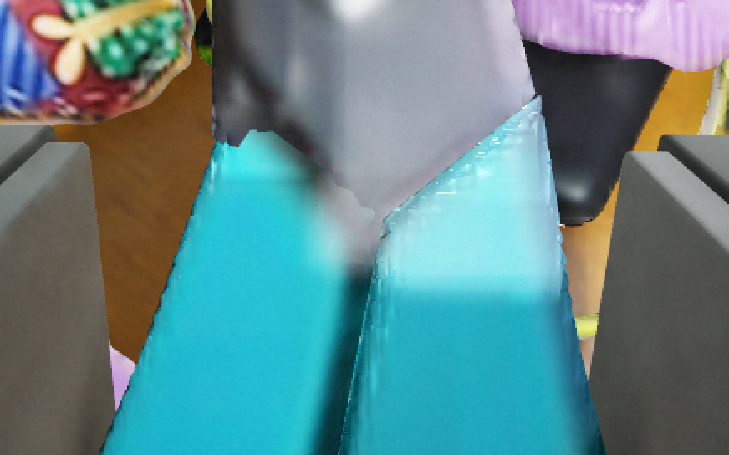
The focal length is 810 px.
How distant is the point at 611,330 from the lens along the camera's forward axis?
65 millimetres

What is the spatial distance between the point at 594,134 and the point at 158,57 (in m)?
0.09

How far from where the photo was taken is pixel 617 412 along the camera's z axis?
0.06 meters

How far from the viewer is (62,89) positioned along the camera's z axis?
149 millimetres

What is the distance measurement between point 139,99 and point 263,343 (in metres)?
0.11

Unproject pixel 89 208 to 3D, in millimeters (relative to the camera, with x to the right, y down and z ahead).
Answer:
(-21, -1, 61)

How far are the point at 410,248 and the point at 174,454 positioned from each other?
2.3cm

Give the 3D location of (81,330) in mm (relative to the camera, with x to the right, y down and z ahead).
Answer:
(-21, 8, 60)

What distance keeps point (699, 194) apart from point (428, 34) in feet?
0.08

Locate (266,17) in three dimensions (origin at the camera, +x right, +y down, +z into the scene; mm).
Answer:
(-8, -17, 65)

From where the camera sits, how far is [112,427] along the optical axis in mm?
64

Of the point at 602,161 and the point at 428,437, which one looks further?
the point at 602,161

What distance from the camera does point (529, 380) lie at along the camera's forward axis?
57mm

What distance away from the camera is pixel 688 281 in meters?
0.05

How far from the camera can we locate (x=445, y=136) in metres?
0.06

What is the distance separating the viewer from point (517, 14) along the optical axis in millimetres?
143

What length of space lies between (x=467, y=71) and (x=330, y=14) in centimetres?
1.2

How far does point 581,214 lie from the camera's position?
0.16 meters

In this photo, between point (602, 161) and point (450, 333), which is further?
point (602, 161)

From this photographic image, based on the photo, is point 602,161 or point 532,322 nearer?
point 532,322
